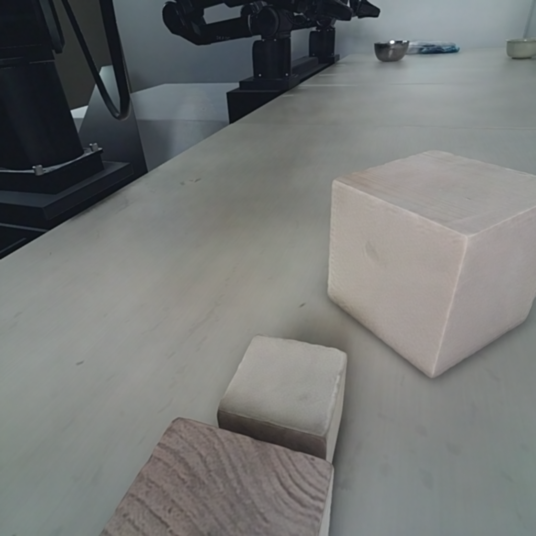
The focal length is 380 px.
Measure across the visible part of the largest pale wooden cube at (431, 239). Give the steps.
Physical span ≈ 12.6 cm
Edge pixels: (431, 150), (431, 377)
Apparent span = 377 − 150 = 227 px
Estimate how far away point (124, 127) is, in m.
0.843
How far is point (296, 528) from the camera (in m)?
0.090
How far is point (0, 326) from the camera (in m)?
0.239
